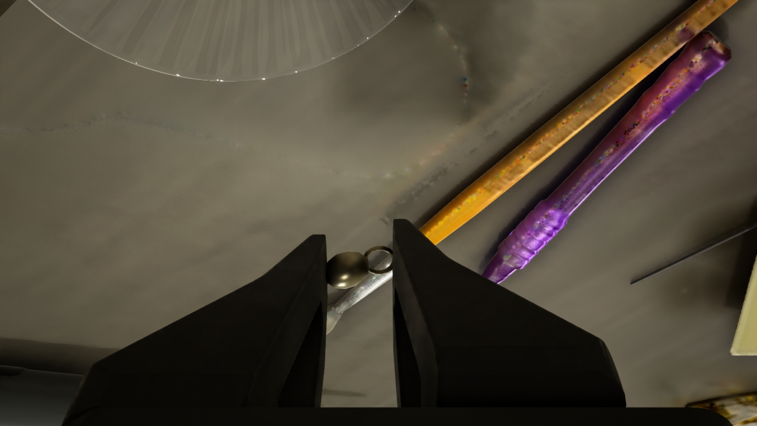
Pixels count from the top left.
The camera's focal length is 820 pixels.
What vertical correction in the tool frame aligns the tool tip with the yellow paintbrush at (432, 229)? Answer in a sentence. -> The gripper should go 4.5 centimeters down.
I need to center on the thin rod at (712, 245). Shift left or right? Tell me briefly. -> Right for the thin rod at (712, 245).
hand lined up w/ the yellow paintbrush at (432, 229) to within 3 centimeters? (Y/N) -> N
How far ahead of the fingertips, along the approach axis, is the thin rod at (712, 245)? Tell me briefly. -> 8.4 centimeters more.
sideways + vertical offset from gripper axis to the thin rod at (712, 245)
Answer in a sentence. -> Go 11.2 centimeters right and 5.4 centimeters down.
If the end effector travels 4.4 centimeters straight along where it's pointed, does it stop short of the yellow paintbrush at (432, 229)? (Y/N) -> Y
